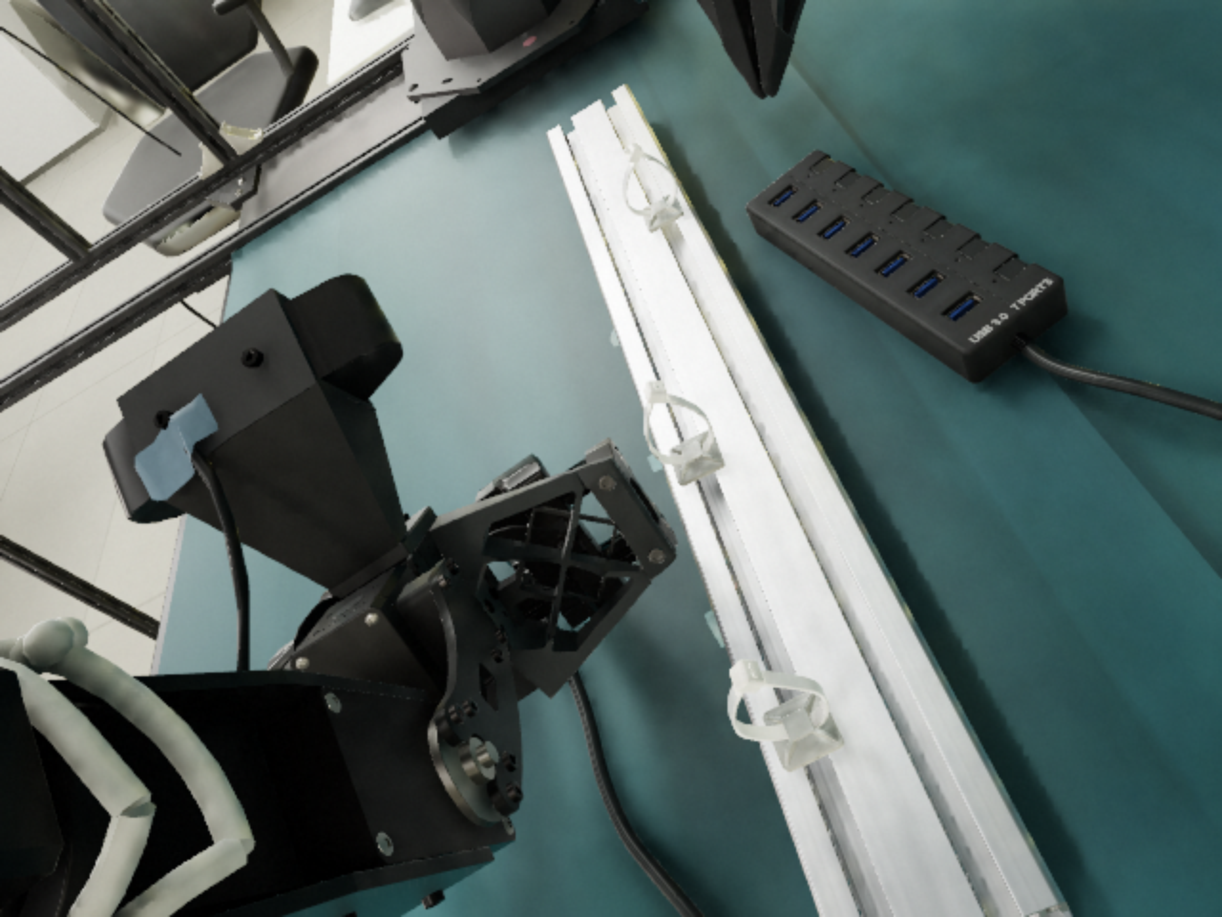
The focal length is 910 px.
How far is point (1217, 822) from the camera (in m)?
0.24
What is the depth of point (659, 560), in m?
0.30
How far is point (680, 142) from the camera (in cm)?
55.9
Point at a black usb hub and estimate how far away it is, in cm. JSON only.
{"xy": [902, 270], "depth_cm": 38.4}
